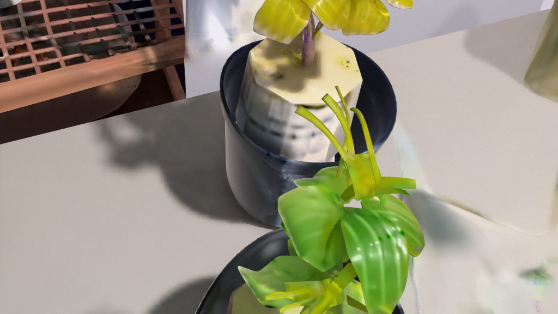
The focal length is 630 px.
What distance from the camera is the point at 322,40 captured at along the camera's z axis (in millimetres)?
312

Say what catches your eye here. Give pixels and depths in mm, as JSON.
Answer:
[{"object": "small potted plant", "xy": [391, 225], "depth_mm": 161}]

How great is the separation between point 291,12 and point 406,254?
12.0cm

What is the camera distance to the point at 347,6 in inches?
9.74

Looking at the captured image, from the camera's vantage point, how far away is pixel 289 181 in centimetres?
30.8

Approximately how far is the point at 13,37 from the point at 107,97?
0.362ft

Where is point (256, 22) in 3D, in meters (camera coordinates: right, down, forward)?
(-0.009, -0.053, 0.246)

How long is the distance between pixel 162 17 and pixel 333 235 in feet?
1.508

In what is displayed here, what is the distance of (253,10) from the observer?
0.478 meters

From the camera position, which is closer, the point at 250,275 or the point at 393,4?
the point at 250,275

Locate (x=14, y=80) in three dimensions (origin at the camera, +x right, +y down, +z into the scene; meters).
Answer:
(-0.208, -0.060, 0.493)

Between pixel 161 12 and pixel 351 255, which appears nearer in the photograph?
pixel 351 255

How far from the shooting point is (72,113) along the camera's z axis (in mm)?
647

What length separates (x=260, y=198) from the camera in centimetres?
33.3

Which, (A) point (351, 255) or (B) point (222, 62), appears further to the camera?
(B) point (222, 62)

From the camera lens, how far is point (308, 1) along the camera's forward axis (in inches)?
9.42

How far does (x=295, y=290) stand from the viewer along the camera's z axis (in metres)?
0.158

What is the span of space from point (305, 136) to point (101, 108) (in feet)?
1.361
